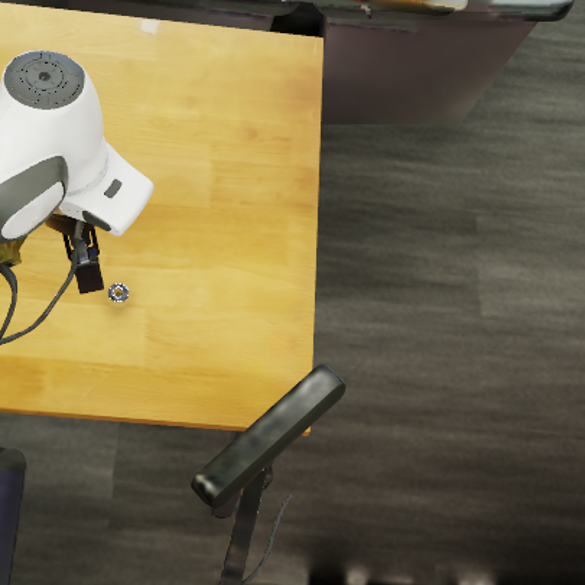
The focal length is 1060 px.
Input: What's the distance between pixel column 267, row 395 and pixel column 42, row 347? (in feet) Roughly is fine. Spell it out.
Output: one foot
Input: How far back from the lens is pixel column 54, row 361? (in feet) Roughly is fine. Spell it out.
Output: four feet
Input: Pixel column 182, row 39 is how far from the camera? (in feet) Roughly is fine. Spell it out.
Output: five feet
Input: Checking: how far is pixel column 74, row 288 from my camera right now? (in feet) Roughly is fine. Spell it out.
Output: four feet
Input: Compute the depth of pixel column 42, row 347 in camera coordinates. (in feet) Roughly is fine. Spell it out.
Output: four feet
Input: From the camera, how far is pixel column 263, row 111? (in feet) Roughly is fine. Spell it out.
Output: five feet
